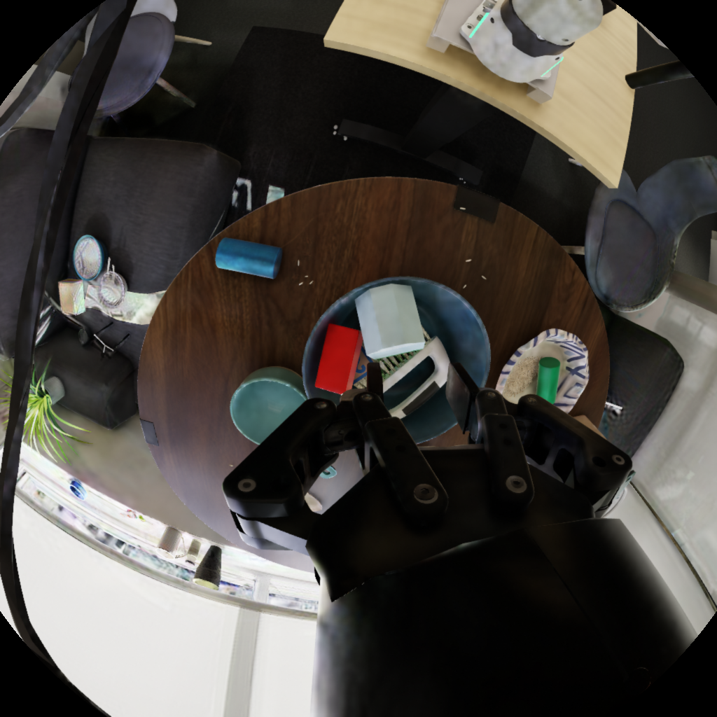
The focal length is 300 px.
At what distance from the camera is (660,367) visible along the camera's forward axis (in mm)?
780

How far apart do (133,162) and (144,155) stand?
5.3 centimetres

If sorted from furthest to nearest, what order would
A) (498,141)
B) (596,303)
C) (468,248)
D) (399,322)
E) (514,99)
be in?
(498,141) → (514,99) → (596,303) → (468,248) → (399,322)

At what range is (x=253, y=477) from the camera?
0.260ft

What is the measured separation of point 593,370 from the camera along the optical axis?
0.357 meters

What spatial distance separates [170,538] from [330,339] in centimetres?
100.8

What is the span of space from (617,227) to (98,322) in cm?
215.5

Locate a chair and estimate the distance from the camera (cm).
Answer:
[649, 244], 82.8 cm

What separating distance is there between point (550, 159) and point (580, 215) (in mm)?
348

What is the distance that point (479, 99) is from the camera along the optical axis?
0.421m

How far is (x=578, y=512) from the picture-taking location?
6.1 centimetres

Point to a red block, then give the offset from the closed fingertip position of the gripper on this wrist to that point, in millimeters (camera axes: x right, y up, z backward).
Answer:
[341,358], offset (-46, 11, -96)

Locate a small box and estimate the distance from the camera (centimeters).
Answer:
(73,301), 80.6 centimeters

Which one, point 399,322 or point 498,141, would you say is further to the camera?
point 498,141

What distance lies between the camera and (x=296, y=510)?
76 millimetres

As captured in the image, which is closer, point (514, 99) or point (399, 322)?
point (399, 322)

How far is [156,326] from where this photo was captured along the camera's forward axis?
30.9 centimetres

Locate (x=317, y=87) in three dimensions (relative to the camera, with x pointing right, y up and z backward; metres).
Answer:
(-0.181, 1.198, -0.951)

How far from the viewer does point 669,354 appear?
0.753 metres

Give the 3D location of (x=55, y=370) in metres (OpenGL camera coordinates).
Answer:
(-1.262, -0.048, -0.807)

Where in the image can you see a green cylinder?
[550, 378]

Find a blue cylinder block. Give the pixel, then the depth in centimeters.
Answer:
(251, 262), 25.6 centimeters
